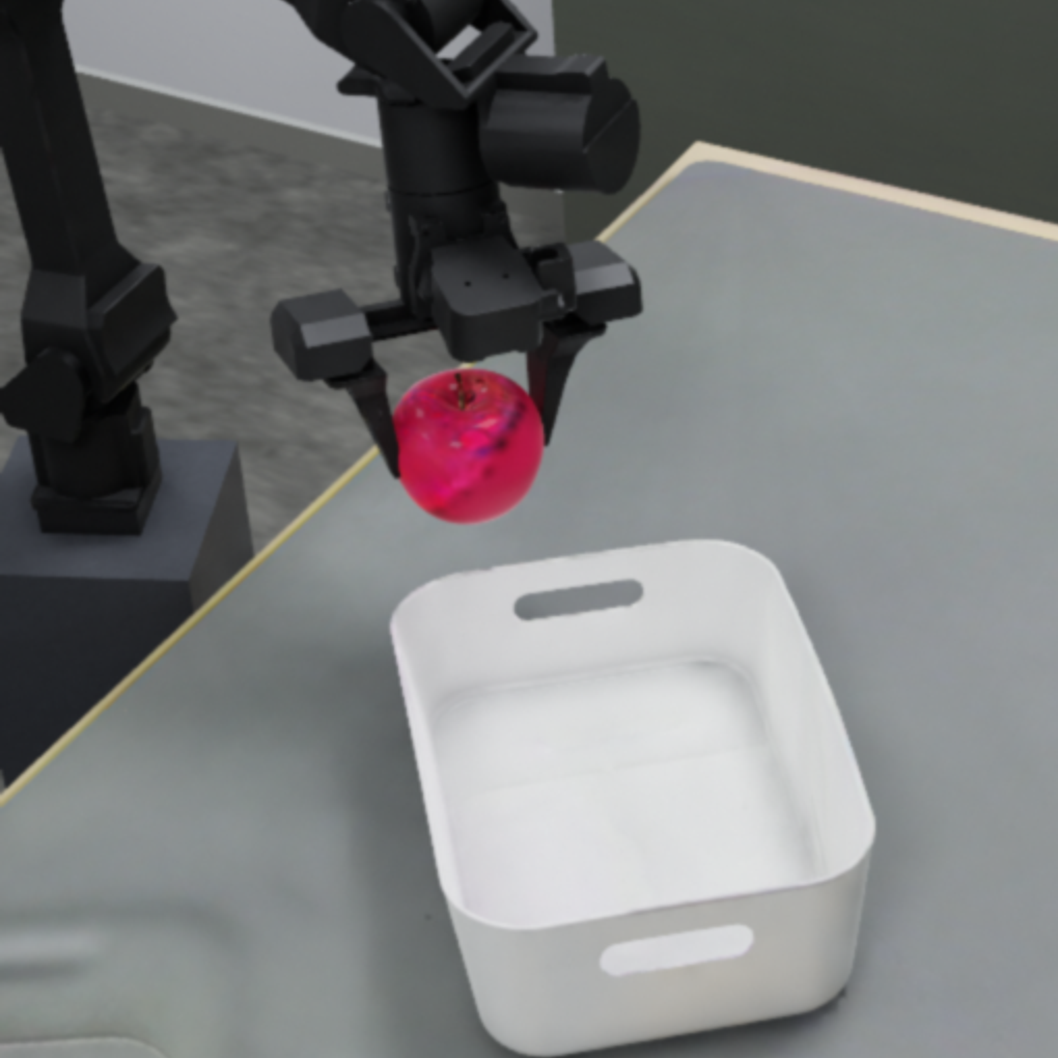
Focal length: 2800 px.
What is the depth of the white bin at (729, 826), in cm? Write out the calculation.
Physical size: about 21.9 cm
Edge pixels: (431, 831), (852, 749)
Size in the image = sqrt((852 - 431)^2 + (831 - 749)^2) = 429 px
Depth = focal length * physical size / size in the image = 2800 * 21.9 / 429 = 142.9 cm
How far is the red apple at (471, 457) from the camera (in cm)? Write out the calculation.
Physical size: about 8.2 cm
Edge pixels: (460, 369), (480, 522)
Size in the image = sqrt((480 - 460)^2 + (522 - 369)^2) = 154 px
Depth = focal length * physical size / size in the image = 2800 * 8.2 / 154 = 149.1 cm
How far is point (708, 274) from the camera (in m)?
1.888
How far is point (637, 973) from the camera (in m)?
1.310
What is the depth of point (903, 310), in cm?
184.7
